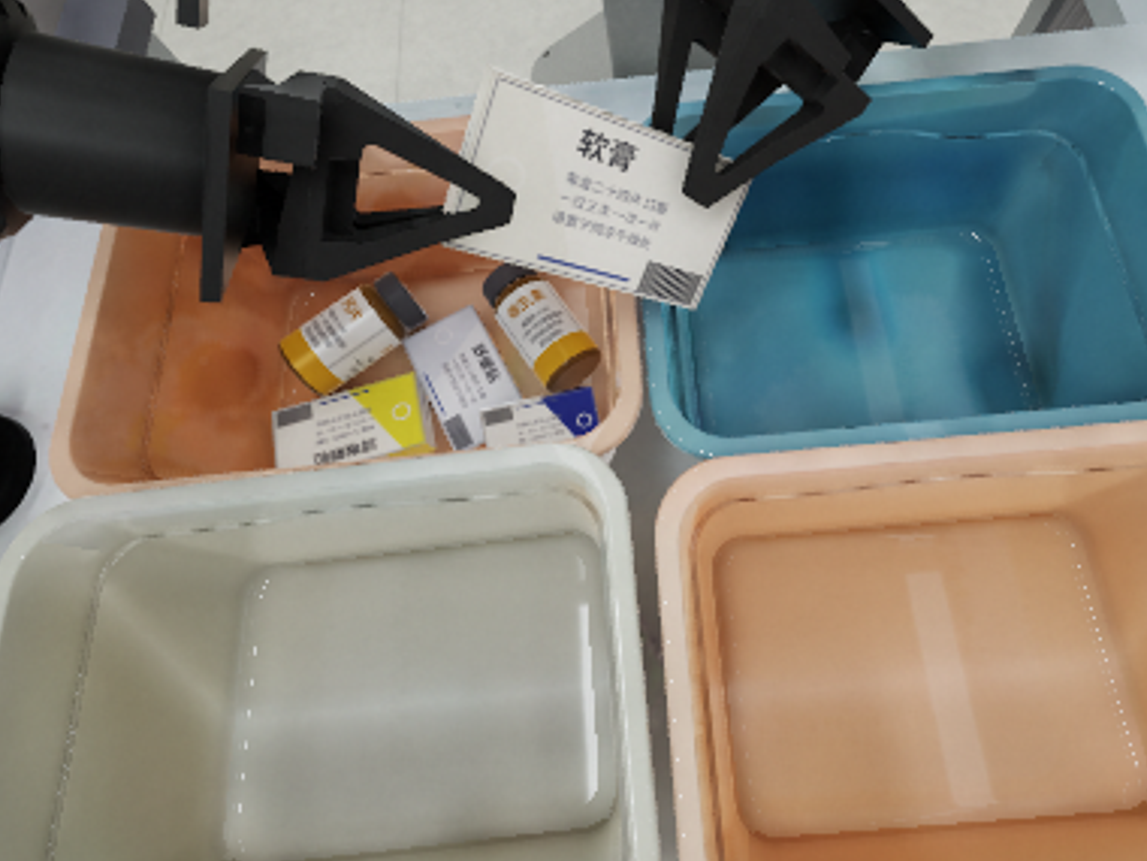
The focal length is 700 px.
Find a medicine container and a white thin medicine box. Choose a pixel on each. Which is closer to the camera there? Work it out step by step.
Medicine container: pixel (339, 345), depth ≈ 52.2 cm
White thin medicine box: pixel (608, 176), depth ≈ 29.2 cm
Depths: 29.2 < 52.2
Answer: white thin medicine box
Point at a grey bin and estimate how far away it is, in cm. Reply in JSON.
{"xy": [390, 714], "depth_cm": 47.3}
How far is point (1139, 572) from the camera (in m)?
0.44
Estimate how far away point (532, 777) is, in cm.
45.5
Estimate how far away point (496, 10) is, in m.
1.70
